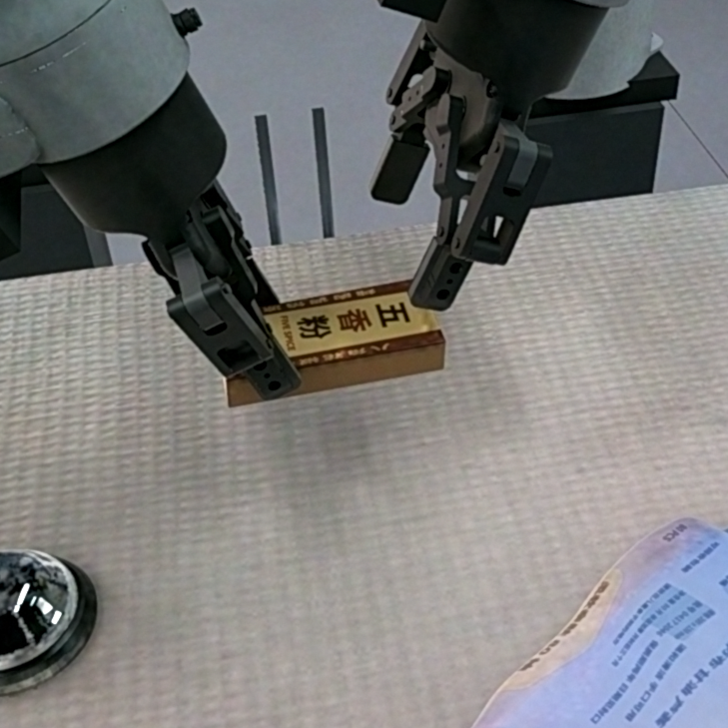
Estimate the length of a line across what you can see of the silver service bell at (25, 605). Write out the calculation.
Actual size: about 6.8 cm
Edge pixels: (25, 549), (25, 691)
Size in the image = 691 - 549 = 142 px
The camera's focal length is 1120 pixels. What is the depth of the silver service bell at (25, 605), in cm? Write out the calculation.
Depth = focal length * actual size / size in the image = 1120 * 6.8 / 142 = 53.6 cm
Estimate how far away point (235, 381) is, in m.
0.560
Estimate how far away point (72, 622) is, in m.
0.561
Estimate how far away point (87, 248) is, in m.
0.916
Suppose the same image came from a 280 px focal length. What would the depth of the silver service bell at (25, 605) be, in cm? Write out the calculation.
Depth = focal length * actual size / size in the image = 280 * 6.8 / 142 = 13.4 cm
